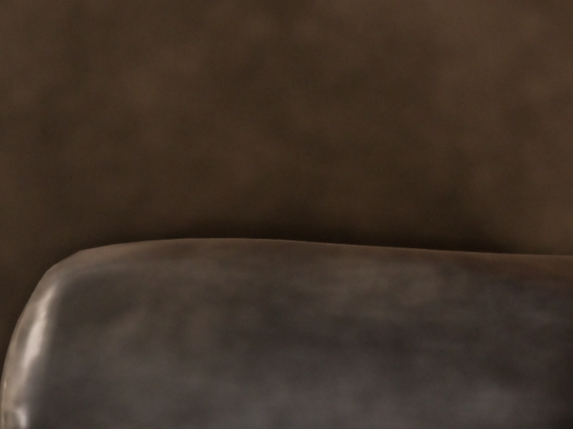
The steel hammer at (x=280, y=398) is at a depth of 7 centimeters.
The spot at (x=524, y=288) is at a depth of 7 centimeters.
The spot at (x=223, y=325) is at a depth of 7 centimeters.
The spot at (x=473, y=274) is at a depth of 7 centimeters.
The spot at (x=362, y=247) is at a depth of 8 centimeters.
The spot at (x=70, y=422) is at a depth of 7 centimeters.
